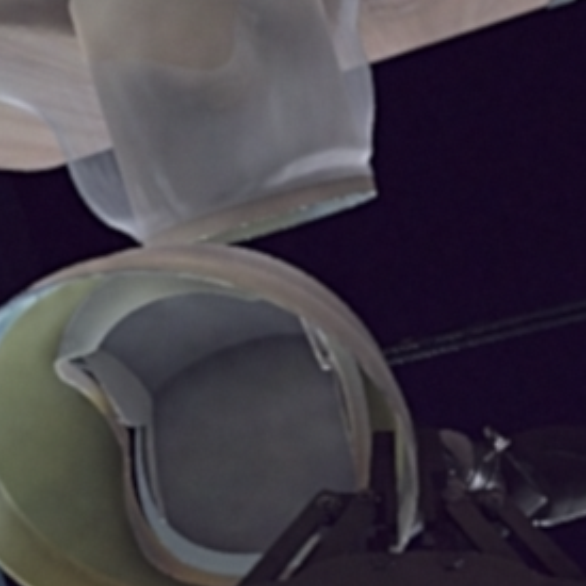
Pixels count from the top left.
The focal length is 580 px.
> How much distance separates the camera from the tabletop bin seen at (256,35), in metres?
0.246
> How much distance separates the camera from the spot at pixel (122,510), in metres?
0.229
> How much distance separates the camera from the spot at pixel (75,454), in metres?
0.226
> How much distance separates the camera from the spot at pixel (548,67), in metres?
1.318
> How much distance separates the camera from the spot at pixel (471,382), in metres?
1.479
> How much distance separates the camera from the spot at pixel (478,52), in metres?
1.350
